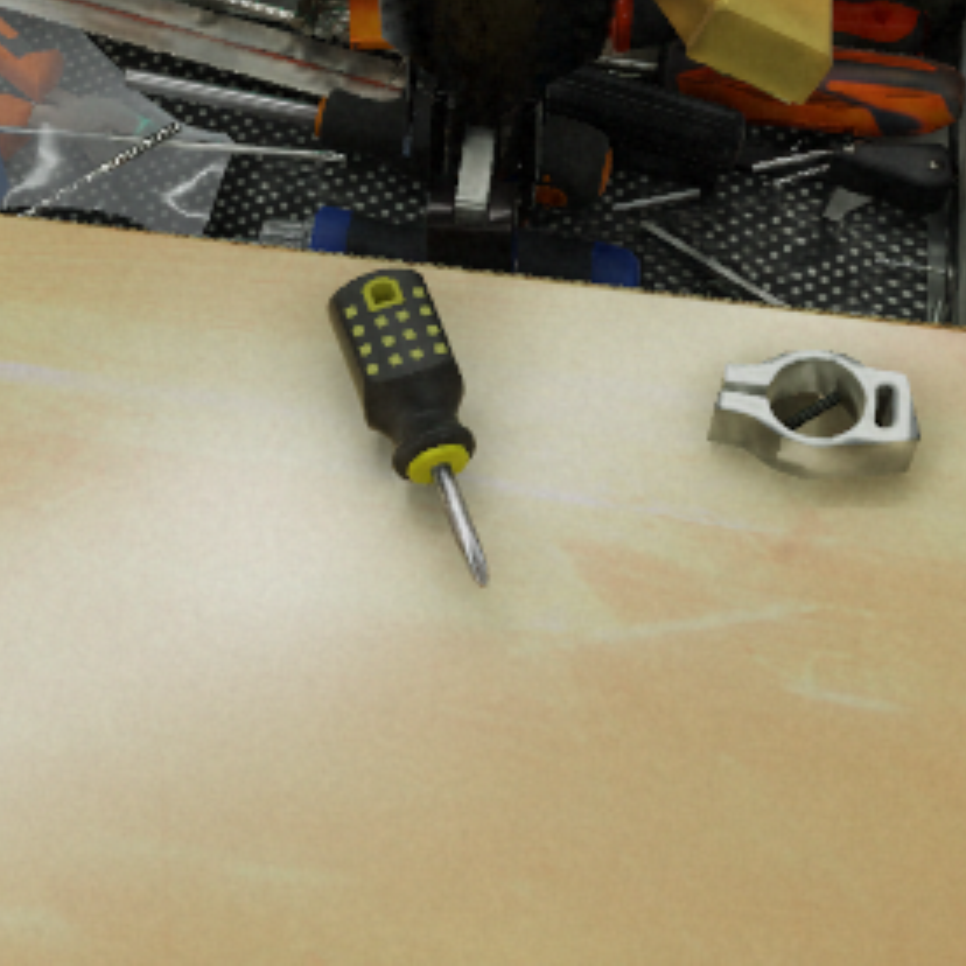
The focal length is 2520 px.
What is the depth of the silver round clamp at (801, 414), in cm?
67.4
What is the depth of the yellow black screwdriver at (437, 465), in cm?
71.7
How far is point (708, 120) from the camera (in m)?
0.884
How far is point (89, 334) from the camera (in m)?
0.743
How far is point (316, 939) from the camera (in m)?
0.629
